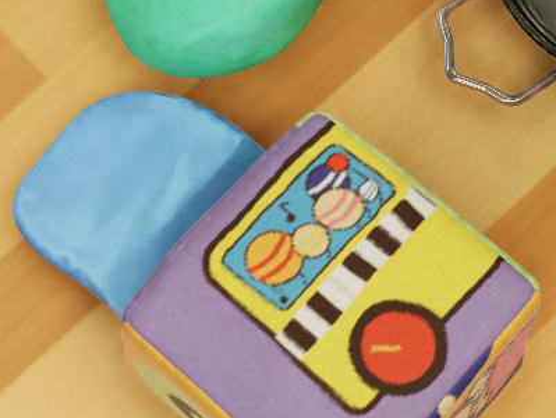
Question: Guess how far the colourful soft cube at pixel <278, 248> is from the lens. Tell me briefly.
Answer: Approximately 31.2 inches.

Question: What's the distance to pixel <121, 167> from the camera position? Answer in a sentence.
Answer: The depth is 34.5 inches.

Question: In this image, is pixel <7, 372> over 24 inches away from the camera? (yes/no)
Answer: Yes.

